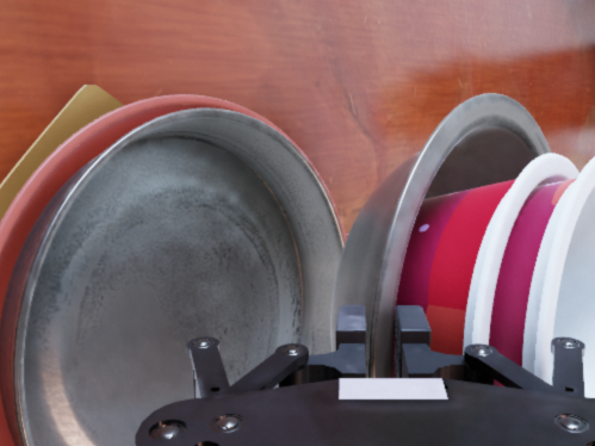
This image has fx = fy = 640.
depth reading for the point at 488,432: 4 inches
which farther the point at 290,423 or the point at 112,136: the point at 112,136
distance camera to the point at 222,118: 8 inches
which nearer the point at 125,239 or the point at 576,369: the point at 576,369
lens-to-point at 57,397 distance: 7 inches
d(the point at 112,136, the point at 488,432): 6 inches
